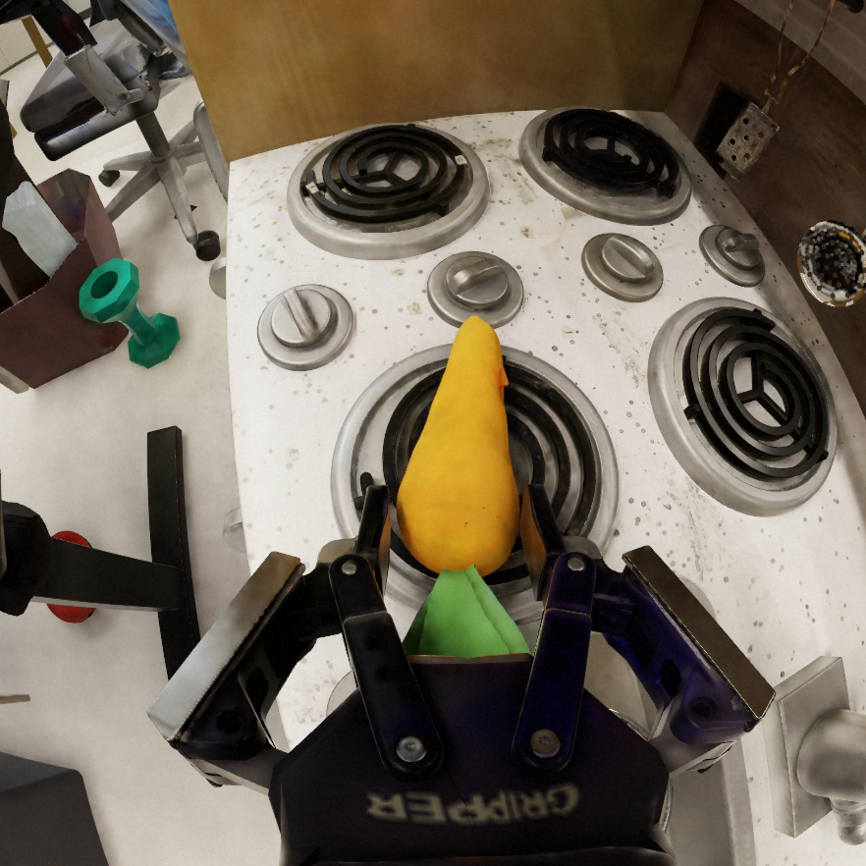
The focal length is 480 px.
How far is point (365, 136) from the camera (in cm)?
29.2
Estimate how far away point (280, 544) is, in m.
0.208
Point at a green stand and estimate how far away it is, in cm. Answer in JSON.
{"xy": [119, 281], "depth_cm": 71.7}
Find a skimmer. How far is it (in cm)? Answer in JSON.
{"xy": [817, 237], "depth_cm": 18.4}
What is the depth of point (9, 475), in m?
0.801
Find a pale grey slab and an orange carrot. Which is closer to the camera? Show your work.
Pale grey slab: at (33, 227), depth ≈ 58.3 cm
Orange carrot: at (438, 494), depth ≈ 15.9 cm
Comparison: 15.9 < 58.3
Closer: orange carrot
